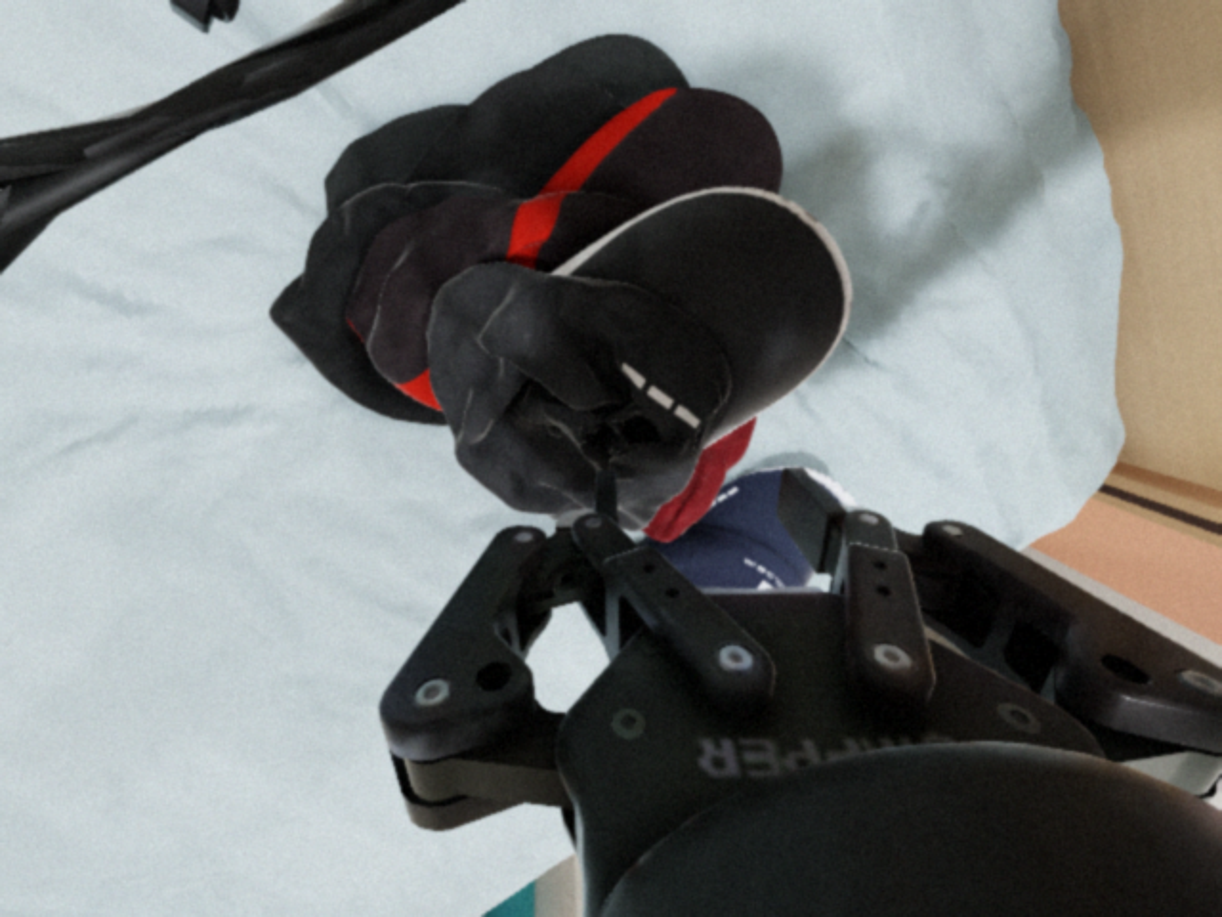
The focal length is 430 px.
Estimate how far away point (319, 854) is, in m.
0.49
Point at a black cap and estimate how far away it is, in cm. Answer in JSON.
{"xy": [506, 342], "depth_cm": 21.1}
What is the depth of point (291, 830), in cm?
46.4
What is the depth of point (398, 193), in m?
0.25
